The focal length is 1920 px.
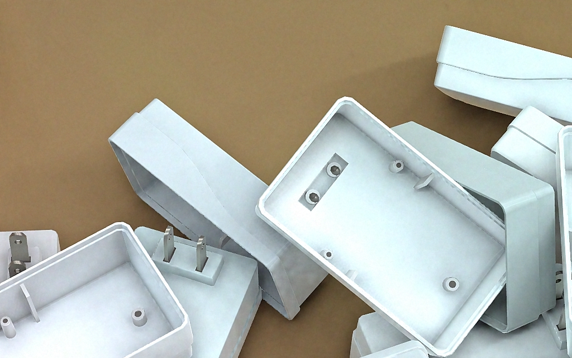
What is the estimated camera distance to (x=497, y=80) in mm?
750

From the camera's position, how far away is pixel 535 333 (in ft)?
2.297

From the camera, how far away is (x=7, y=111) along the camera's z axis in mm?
792

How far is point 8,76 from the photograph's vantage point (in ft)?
2.637

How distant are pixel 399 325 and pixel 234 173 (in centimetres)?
8.7

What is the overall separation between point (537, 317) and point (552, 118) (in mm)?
97

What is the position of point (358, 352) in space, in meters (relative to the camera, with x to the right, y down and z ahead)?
(0.027, 0.064, 0.708)

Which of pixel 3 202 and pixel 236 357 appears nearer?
pixel 236 357

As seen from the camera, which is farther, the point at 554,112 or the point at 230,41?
the point at 230,41

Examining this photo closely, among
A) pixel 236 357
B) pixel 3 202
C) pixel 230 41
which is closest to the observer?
pixel 236 357

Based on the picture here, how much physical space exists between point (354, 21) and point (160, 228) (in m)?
0.137

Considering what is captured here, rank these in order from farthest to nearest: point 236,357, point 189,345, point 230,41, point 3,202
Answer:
point 230,41 > point 3,202 > point 236,357 > point 189,345

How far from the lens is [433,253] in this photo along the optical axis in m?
0.698

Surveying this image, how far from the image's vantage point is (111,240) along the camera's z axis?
692mm

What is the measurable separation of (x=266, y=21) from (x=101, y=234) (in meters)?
0.174

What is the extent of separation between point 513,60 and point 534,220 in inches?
3.92

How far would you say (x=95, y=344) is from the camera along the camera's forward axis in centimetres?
69.0

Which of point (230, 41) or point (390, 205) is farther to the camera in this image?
point (230, 41)

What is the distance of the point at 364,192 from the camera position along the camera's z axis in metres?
0.696

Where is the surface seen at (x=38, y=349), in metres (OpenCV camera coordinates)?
(-0.089, 0.061, 0.691)

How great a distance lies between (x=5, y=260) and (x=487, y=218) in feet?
0.589

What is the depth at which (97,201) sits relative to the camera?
2.512 ft

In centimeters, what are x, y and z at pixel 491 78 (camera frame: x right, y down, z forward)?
(8.0, -3.9, 75.1)
